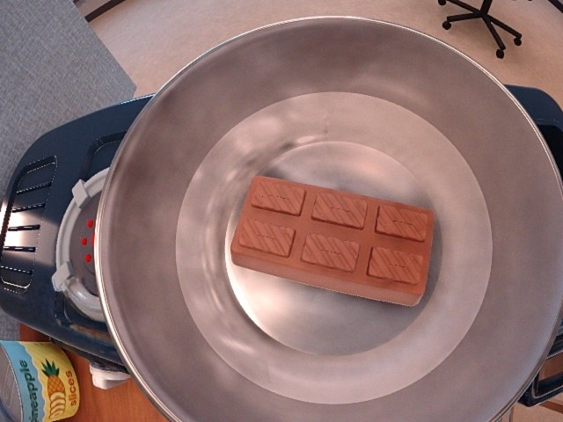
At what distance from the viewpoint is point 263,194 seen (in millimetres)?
88

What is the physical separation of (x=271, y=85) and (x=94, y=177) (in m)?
0.112

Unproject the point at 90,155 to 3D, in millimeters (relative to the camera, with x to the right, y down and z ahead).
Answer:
(-122, -36, 140)

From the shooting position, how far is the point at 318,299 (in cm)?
8.8

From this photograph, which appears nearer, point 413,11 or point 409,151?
point 409,151

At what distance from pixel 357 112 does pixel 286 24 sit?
0.148 feet

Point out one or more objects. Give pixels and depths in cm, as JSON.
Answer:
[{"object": "brown chocolate bar", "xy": [376, 261], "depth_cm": 7.6}]

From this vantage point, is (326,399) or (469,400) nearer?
(469,400)

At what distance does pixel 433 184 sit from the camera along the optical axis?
9.3cm

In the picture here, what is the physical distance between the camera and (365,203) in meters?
0.082

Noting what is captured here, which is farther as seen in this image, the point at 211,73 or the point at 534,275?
the point at 211,73

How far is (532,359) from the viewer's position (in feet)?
0.104

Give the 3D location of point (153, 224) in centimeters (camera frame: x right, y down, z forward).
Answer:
(-3.8, 0.4, 7.4)

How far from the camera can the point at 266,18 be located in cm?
135.2

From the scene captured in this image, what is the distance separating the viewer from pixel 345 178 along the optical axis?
0.333 feet

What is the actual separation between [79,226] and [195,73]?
0.365ft

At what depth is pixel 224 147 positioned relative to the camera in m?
0.097

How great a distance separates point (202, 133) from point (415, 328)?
9.8cm
